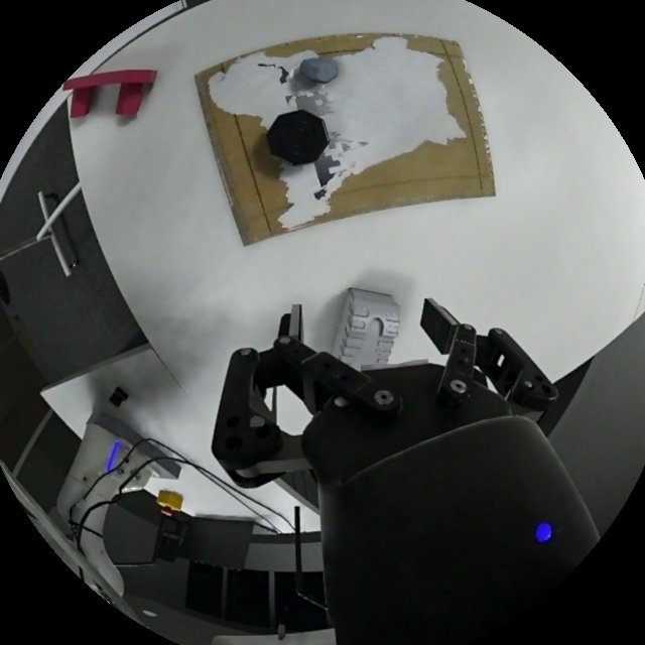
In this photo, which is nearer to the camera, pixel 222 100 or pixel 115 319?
pixel 222 100

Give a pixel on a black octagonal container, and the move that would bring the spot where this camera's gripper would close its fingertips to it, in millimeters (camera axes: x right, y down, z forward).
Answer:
(288, 141), offset (-56, -138, -11)

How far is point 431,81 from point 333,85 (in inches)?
4.23

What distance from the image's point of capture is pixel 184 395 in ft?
1.109

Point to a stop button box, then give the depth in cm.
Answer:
(169,502), 55.1 cm

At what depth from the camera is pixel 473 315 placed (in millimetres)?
297

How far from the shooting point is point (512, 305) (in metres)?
0.293

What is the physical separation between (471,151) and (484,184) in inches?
1.64

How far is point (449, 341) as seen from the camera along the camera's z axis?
129 mm

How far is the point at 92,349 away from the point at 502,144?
208.3 cm

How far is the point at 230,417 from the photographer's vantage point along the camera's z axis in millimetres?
74

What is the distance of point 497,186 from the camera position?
0.207 metres

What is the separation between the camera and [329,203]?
215 mm

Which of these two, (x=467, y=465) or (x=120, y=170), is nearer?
(x=467, y=465)

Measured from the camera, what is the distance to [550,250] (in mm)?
247

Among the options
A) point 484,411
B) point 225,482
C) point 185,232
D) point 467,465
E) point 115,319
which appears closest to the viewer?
point 467,465

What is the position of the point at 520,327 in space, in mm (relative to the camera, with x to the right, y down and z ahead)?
(335, 8, 316)

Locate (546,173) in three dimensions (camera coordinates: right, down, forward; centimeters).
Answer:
(31.4, -20.8, 18.8)

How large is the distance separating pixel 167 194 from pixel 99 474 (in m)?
0.535
